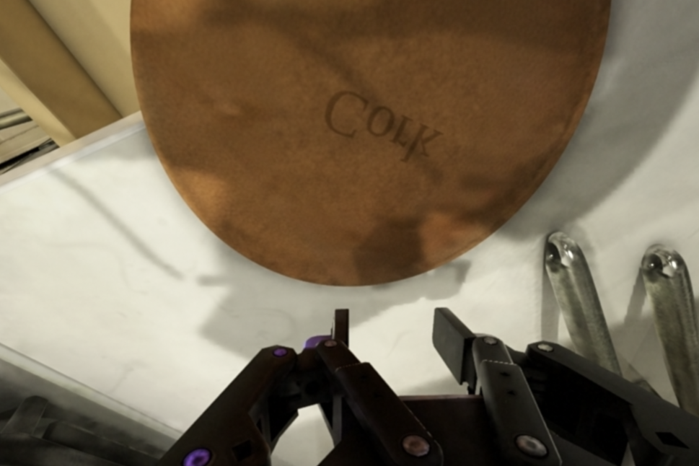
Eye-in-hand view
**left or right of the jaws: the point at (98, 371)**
Left, no doubt.

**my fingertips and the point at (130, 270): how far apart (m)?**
That's about 0.142 m.

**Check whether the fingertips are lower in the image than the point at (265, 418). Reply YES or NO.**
NO.

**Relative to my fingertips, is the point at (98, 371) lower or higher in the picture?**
In the picture, the point at (98, 371) appears lower than the fingertips.

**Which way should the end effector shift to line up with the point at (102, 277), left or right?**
Left.

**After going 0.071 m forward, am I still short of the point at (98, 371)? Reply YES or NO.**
NO.

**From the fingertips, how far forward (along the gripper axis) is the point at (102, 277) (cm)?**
Around 1.0 cm forward.

